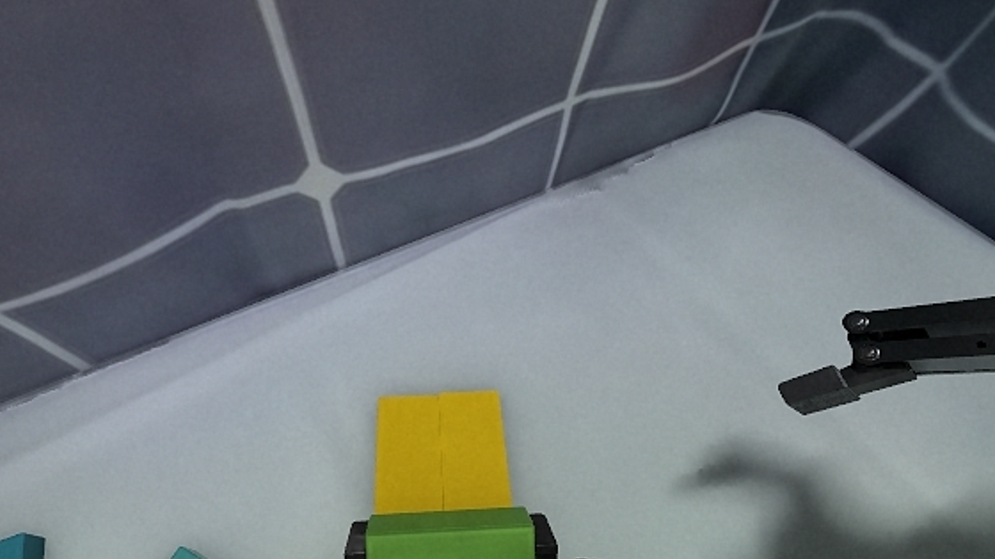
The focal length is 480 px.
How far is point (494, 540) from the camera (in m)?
0.171
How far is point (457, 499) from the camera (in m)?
0.215
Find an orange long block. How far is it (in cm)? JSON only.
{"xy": [466, 478], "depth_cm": 22.0}
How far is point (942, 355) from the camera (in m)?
0.134
